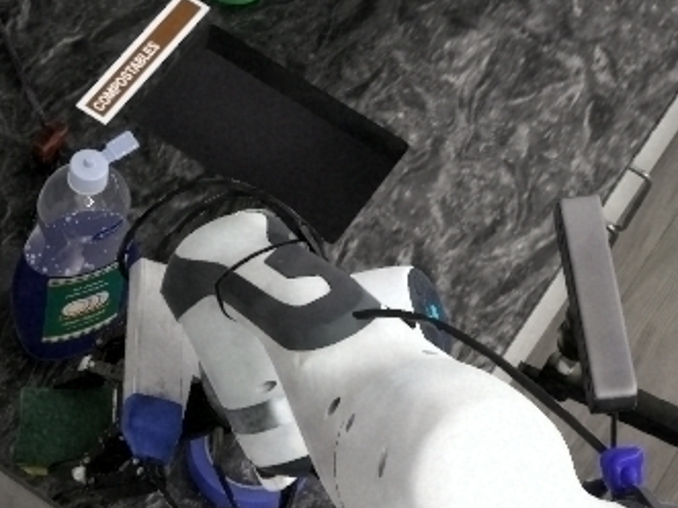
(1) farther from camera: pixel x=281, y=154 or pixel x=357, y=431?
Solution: pixel x=281, y=154
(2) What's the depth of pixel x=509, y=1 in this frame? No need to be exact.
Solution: about 1.9m
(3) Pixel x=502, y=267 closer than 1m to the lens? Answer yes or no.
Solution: no
